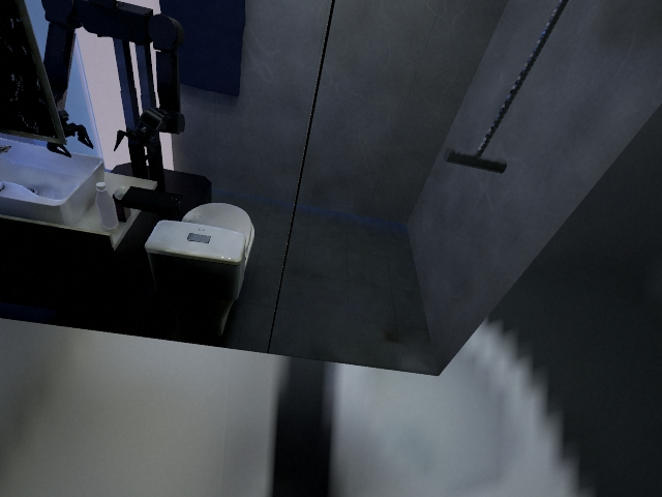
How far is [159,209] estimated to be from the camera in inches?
52.09

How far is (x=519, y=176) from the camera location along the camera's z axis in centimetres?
164.5

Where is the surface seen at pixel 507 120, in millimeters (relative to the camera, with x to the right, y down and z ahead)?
(862, -624, 1823)

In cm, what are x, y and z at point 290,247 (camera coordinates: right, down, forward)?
(-28.1, -0.4, 256.6)

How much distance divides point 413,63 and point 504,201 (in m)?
1.07

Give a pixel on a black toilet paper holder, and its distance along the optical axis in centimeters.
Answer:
(145, 200), 132.0 centimeters

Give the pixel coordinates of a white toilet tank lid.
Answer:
(222, 250)

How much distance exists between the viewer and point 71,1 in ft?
4.84

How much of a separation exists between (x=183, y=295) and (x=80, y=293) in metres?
0.43

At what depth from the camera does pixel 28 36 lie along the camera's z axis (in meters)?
0.96

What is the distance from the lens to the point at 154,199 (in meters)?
1.33

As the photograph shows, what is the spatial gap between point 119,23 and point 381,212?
2040 millimetres

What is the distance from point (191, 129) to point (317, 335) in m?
1.63

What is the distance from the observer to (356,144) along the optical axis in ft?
8.52

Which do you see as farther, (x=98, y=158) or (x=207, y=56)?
(x=207, y=56)

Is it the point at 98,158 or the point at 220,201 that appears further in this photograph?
the point at 220,201

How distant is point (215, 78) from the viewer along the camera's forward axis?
88.76 inches

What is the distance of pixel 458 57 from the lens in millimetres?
2211

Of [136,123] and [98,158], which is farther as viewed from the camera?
[136,123]
